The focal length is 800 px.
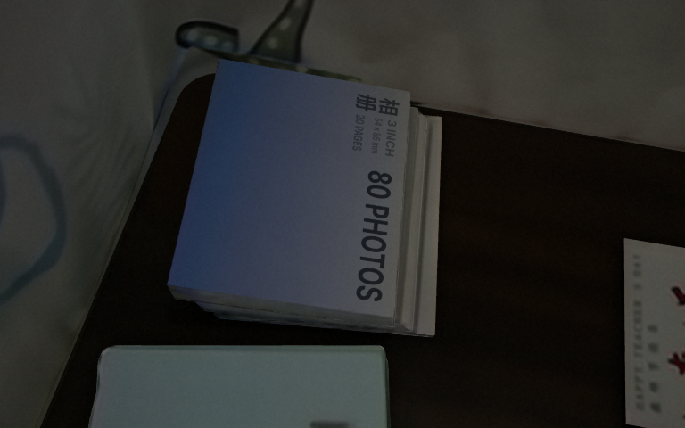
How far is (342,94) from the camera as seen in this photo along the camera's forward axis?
1.599 ft

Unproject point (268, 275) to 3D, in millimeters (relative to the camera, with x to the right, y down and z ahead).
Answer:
(-39, 33, 423)

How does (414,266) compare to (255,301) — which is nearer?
(255,301)

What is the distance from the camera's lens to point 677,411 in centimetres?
41.3

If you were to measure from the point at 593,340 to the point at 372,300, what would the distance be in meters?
0.12

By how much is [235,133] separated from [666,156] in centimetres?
26.8

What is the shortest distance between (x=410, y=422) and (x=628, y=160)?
21.9cm

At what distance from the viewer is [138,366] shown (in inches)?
16.18

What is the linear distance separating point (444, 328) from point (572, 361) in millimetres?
70

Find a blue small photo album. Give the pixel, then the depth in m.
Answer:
(300, 204), 0.447 m

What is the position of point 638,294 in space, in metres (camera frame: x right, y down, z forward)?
(0.165, 0.045, 0.446)

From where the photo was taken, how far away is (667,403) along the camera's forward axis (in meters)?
0.41

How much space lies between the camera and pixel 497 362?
1.419 ft

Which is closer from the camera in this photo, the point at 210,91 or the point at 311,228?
the point at 311,228

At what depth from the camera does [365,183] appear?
1.511 ft

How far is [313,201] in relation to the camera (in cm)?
44.9

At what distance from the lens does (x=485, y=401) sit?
421 mm

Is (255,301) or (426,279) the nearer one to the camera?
(255,301)
